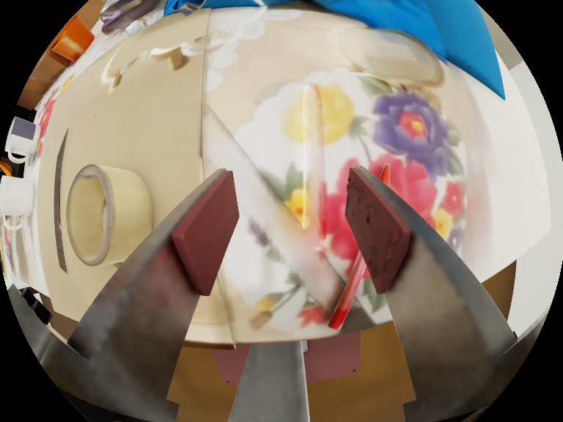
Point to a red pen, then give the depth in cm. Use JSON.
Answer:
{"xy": [339, 317], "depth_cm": 14.2}

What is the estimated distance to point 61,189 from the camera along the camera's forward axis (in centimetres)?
16.5

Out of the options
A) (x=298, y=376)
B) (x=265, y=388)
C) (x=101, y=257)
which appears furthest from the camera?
(x=298, y=376)

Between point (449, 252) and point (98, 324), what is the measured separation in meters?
0.059

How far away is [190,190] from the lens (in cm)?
15.6

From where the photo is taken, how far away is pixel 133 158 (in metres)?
0.159

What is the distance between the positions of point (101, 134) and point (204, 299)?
23.9 centimetres

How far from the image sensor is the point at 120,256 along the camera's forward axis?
0.418 ft

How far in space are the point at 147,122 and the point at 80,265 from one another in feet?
0.705

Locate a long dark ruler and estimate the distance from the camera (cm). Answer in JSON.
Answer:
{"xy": [58, 212], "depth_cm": 16.2}

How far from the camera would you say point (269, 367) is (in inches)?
13.76

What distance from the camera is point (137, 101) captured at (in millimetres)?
161

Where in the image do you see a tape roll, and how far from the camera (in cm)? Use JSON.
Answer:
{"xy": [112, 197], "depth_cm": 10.9}

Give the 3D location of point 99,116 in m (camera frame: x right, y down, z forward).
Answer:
(-0.249, -0.129, 0.164)

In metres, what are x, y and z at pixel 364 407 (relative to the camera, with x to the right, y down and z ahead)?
(0.639, 1.513, 0.866)

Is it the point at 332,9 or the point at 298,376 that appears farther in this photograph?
the point at 298,376

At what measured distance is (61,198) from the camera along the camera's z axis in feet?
0.539

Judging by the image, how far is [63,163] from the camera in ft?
0.544

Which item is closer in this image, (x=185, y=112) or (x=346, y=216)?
(x=346, y=216)

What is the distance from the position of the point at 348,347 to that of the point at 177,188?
770 mm
